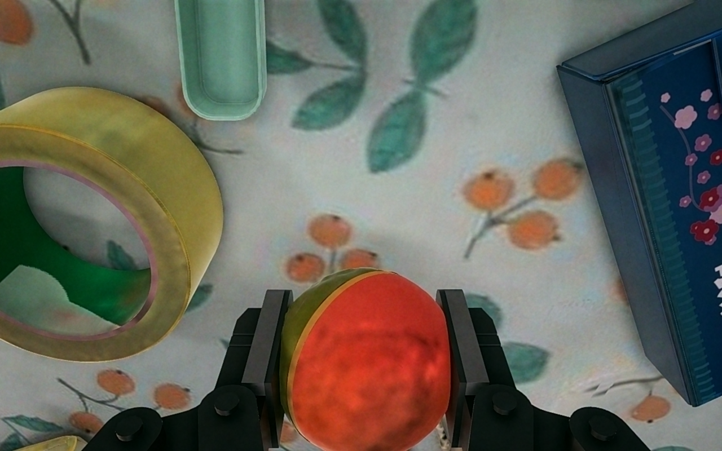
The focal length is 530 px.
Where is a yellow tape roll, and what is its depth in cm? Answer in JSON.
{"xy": [129, 165], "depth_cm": 18.0}
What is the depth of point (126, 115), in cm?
20.0
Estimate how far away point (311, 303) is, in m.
0.13
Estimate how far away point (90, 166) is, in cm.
17.8
